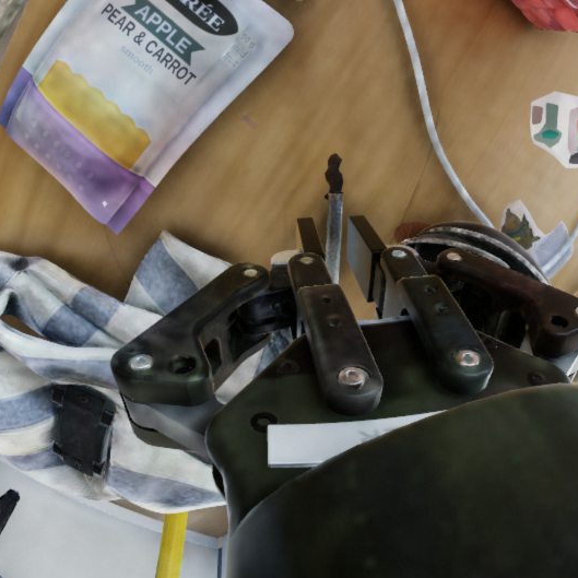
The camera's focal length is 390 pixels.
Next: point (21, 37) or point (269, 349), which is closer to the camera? point (21, 37)
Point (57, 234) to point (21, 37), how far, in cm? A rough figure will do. 10
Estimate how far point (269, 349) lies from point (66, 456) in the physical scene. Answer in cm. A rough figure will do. 13
